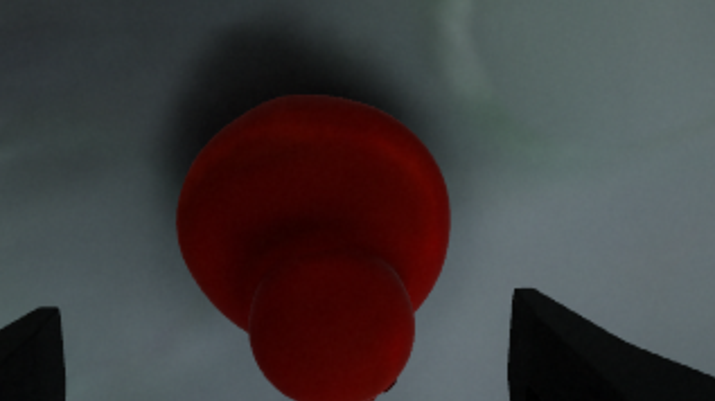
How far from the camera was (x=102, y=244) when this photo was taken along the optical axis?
0.274 m

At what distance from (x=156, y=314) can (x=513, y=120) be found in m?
0.078

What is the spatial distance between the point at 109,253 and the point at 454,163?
2.65 inches

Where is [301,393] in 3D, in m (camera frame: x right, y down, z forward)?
(-0.009, 0.032, 0.242)

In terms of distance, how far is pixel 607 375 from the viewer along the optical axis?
14.5cm

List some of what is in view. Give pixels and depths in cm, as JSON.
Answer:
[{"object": "red rubber duck", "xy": [350, 257], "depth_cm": 24.4}]

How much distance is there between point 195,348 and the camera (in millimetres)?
286

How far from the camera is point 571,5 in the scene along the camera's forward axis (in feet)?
0.834

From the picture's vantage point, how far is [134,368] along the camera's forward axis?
0.945ft

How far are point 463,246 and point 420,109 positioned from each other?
0.030 m

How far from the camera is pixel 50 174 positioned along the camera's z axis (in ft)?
0.873

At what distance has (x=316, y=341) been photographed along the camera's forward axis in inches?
9.29

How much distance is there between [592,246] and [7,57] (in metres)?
0.114

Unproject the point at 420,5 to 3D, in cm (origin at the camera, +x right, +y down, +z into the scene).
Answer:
(1.1, -3.4, 25.3)

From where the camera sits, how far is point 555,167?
0.270 metres
